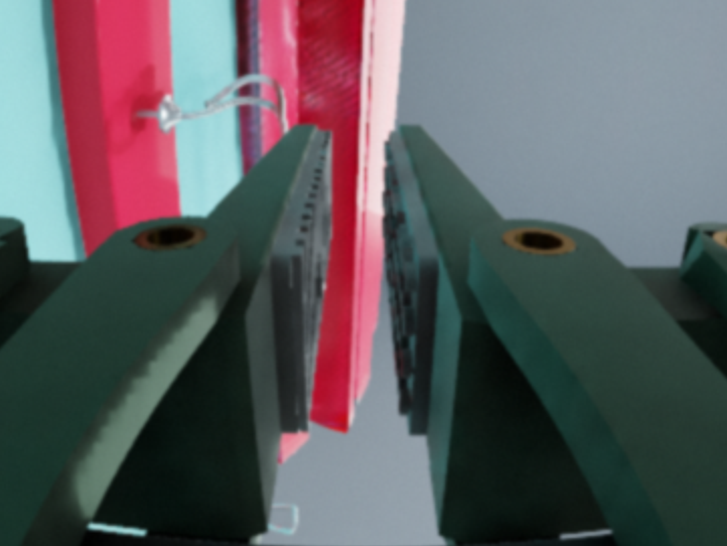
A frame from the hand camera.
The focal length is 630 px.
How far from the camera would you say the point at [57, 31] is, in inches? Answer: 6.3 in
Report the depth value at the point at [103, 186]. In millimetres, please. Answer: 185 mm
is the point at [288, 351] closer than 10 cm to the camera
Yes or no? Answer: Yes
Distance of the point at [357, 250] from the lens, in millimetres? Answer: 386 mm
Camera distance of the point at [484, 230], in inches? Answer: 2.0 in
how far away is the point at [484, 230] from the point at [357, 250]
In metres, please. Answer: 0.335 m
